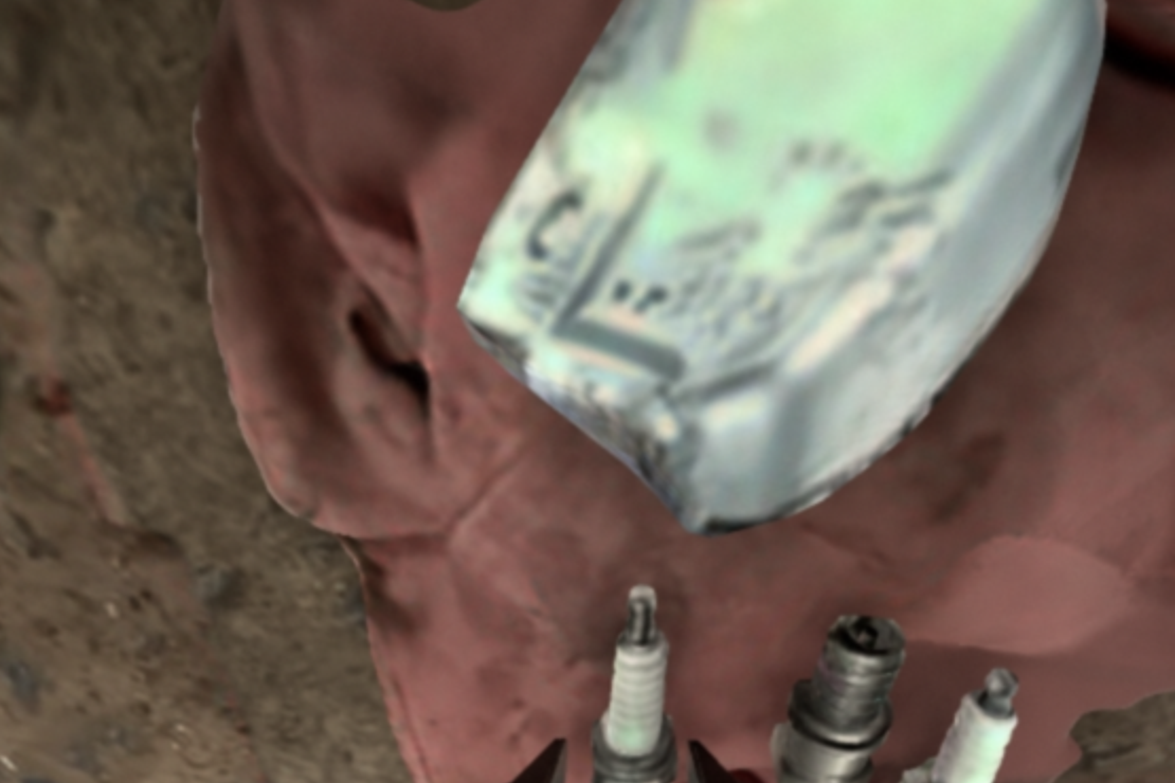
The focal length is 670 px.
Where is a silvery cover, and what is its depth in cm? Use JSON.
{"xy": [807, 216], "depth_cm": 8.6}
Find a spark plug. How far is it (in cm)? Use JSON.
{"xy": [809, 771], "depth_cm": 13.7}
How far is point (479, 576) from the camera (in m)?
0.14
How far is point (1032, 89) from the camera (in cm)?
8.0
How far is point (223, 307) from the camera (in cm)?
12.3
